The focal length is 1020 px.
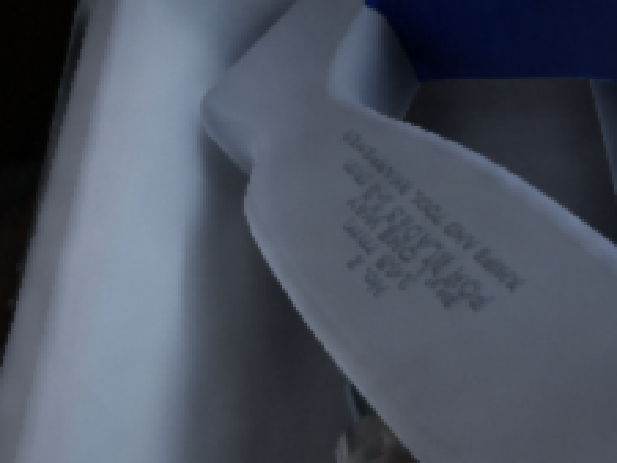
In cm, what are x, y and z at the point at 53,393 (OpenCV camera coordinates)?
(-3.0, 1.9, 11.6)

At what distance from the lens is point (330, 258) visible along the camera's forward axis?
0.128 meters

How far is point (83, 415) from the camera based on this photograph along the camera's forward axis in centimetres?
12.0

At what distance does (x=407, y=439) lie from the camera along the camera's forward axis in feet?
0.333

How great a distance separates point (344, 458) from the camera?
123 mm

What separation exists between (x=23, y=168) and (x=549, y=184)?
85 millimetres

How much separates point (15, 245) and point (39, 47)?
0.148 feet

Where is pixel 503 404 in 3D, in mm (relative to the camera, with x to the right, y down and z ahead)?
(18, 16, 95)

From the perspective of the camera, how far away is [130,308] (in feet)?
0.455

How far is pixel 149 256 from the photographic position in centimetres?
14.9

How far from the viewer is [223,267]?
169mm

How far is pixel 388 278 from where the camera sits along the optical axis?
119 millimetres

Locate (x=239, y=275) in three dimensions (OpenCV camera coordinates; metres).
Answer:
(-0.012, 0.008, 0.174)

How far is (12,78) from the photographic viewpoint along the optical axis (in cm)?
18.2
